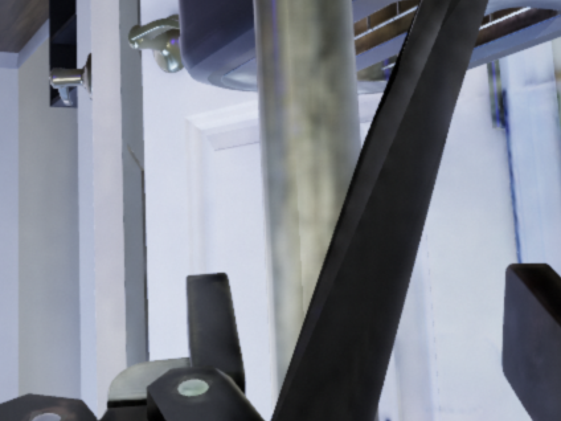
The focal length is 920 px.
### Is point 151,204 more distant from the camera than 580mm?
Yes

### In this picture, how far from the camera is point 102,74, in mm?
1083mm

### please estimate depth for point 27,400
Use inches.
4.6in

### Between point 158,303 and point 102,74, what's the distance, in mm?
283mm

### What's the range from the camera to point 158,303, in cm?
101.4cm

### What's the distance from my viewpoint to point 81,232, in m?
1.784m

